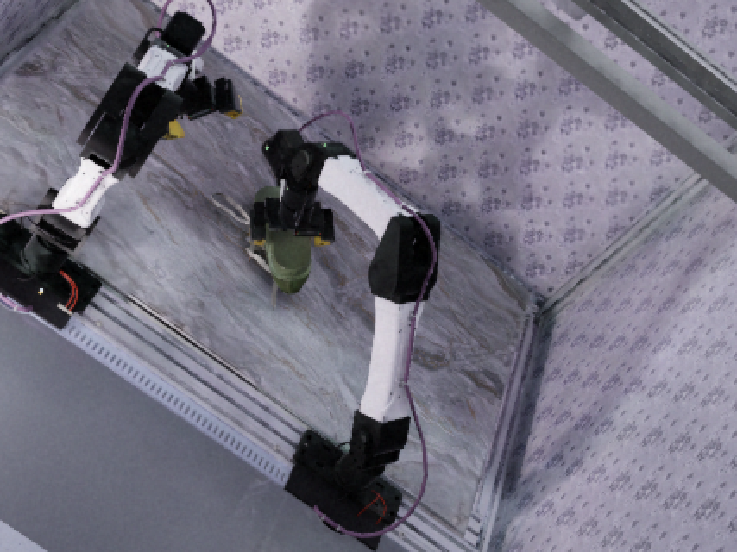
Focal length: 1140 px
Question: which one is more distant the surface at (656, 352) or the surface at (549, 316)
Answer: The surface at (549, 316).

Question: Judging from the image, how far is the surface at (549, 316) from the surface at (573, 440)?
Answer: Approximately 1.7 feet.

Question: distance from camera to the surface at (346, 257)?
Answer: Approximately 7.3 feet.

